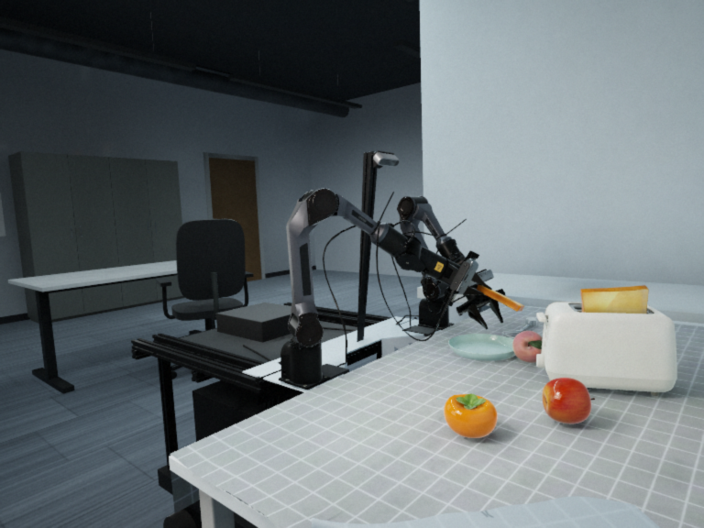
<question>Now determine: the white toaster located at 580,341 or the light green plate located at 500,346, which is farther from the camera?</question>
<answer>The light green plate.</answer>
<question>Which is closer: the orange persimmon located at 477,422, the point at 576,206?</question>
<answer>The orange persimmon located at 477,422.</answer>
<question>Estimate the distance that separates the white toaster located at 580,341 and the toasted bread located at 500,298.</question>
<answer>0.240 metres.</answer>
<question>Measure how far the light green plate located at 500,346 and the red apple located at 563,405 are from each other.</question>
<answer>0.468 metres.</answer>
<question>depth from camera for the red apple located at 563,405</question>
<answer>0.767 metres.</answer>
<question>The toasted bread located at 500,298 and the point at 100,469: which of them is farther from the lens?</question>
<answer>The point at 100,469.</answer>
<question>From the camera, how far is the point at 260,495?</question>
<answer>0.622 metres.</answer>
